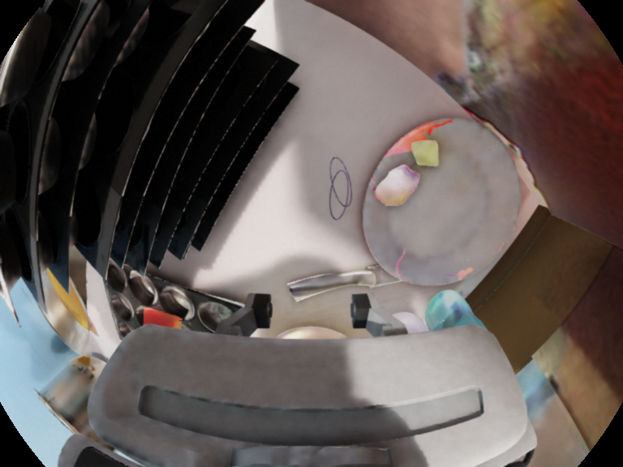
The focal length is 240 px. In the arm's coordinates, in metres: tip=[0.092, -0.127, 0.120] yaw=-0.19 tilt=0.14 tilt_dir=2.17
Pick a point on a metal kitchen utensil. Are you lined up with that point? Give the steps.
Metal kitchen utensil: pixel (314, 285)
Going straight down, the gripper lands at: (323, 226)
Gap right in the image ≈ -0.012 m
Gap up in the image ≈ -0.083 m
Image right, in the arm's axes = (cos(yaw), sin(yaw)) = (cos(-0.19), sin(-0.19)) = (0.982, -0.189)
Image up, in the arm's axes = (-sin(yaw), cos(yaw)) = (0.189, 0.982)
Move = gap right * image right + gap up * image up = -0.012 * (0.982, -0.189) + (-0.083) * (0.189, 0.982) = (-0.027, -0.079) m
Target = tip + move = (0.092, -0.127) + (-0.027, -0.079) = (0.065, -0.206) m
Distance to move = sqrt((-0.027)^2 + (-0.079)^2) = 0.083 m
Lined up (within 0.02 m)? 0.083 >= 0.02, so no
